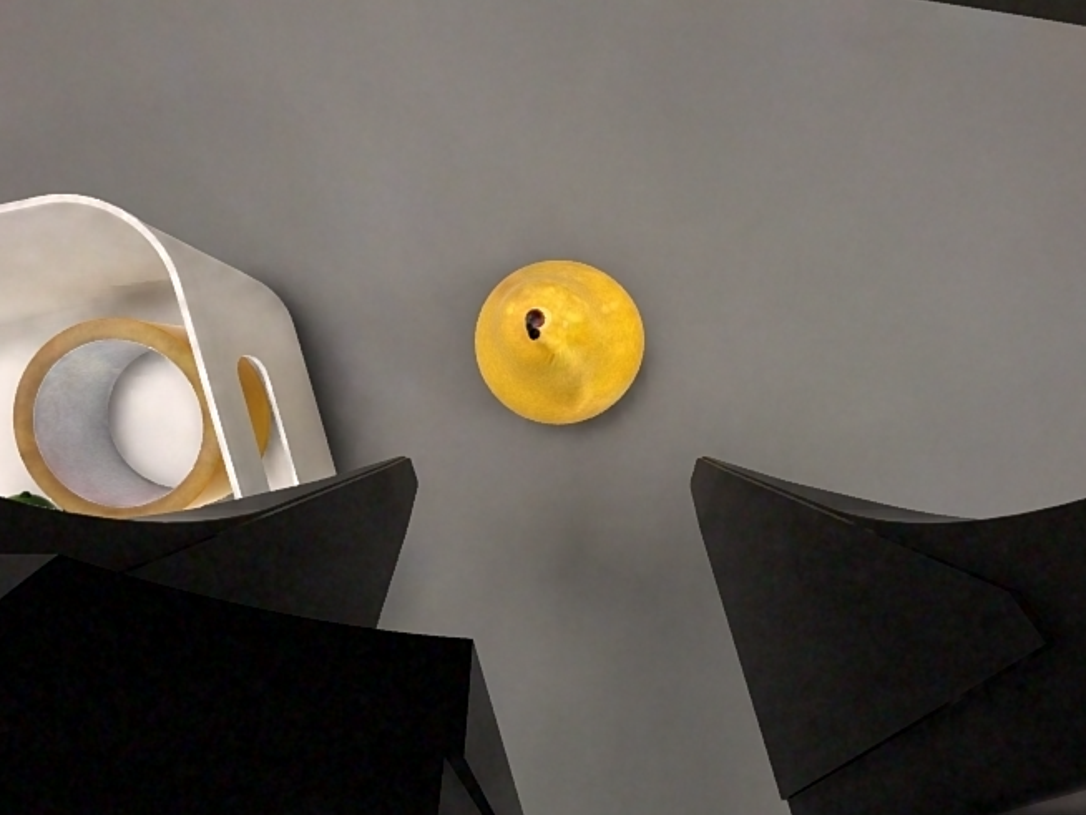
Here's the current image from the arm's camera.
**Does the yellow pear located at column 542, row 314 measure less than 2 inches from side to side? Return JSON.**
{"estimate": false}

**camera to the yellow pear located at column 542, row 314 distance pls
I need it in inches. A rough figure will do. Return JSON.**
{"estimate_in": 7}

